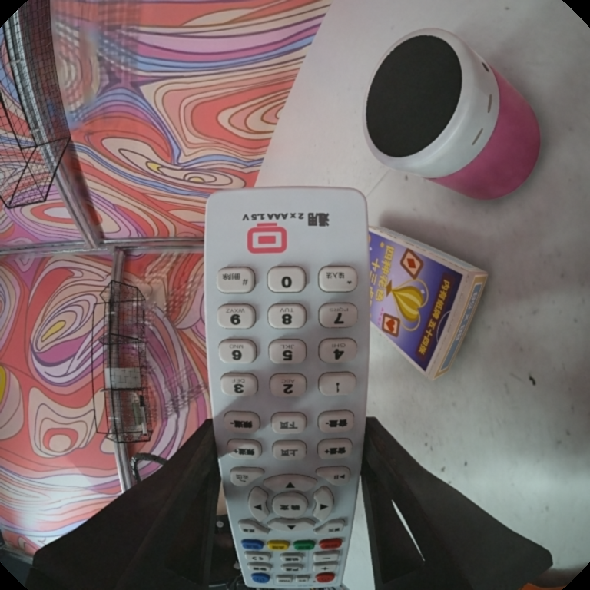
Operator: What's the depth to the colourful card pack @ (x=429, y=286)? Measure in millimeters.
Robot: Around 122 millimetres.
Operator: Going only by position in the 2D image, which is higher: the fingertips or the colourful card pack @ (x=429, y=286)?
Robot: The colourful card pack @ (x=429, y=286).
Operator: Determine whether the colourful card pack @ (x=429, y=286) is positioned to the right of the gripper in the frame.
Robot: Yes.
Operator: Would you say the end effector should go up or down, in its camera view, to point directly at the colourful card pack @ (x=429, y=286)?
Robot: Up.
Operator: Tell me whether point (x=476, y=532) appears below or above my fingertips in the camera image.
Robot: Below.
